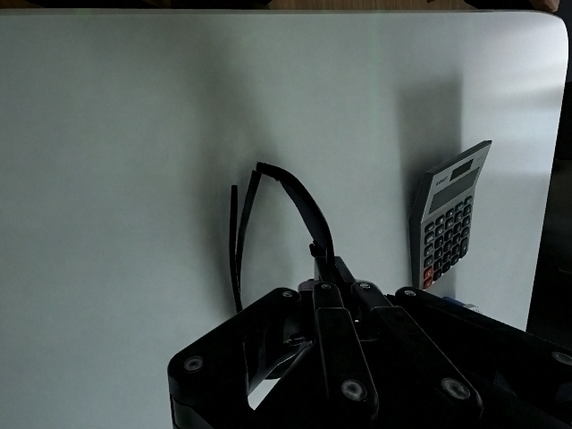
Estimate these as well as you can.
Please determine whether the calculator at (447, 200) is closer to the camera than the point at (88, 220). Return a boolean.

false

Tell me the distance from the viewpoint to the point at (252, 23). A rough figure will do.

around 0.14 metres

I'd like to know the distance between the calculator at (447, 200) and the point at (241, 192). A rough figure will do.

around 0.21 metres

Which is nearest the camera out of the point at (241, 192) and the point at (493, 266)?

the point at (241, 192)

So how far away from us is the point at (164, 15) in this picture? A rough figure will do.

around 0.12 metres

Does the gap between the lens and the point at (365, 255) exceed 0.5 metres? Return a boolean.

false

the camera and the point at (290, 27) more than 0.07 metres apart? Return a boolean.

true

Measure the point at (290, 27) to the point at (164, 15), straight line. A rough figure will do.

around 0.07 metres

